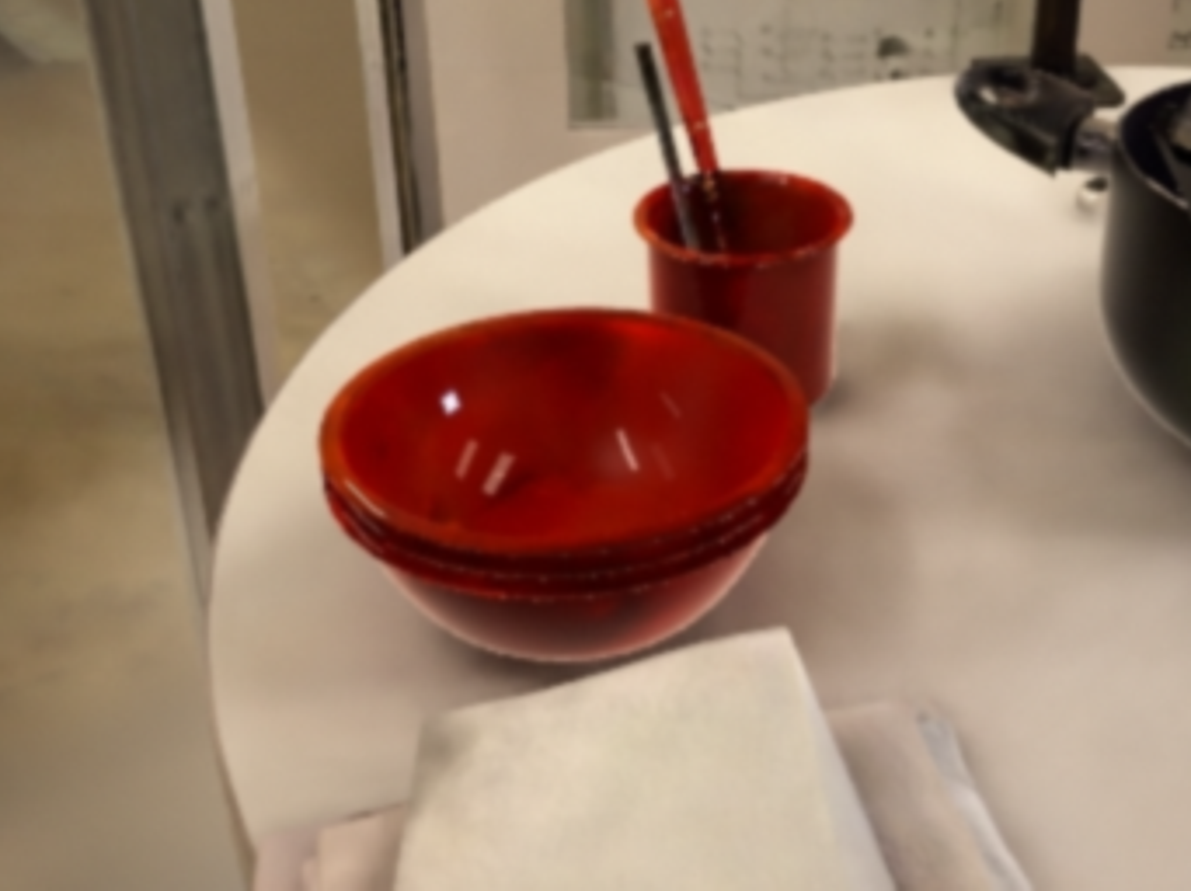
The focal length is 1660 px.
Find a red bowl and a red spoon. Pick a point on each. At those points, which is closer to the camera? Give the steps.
Red bowl: pixel (562, 401), depth: about 62.9 cm
Red spoon: pixel (663, 19), depth: about 70.3 cm
Depths: 62.9 < 70.3
Closer to the camera: red bowl
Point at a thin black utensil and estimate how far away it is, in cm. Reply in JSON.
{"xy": [663, 140], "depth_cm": 70.9}
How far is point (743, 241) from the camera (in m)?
0.733
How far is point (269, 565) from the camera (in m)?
0.602
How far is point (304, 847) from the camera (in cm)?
47.5
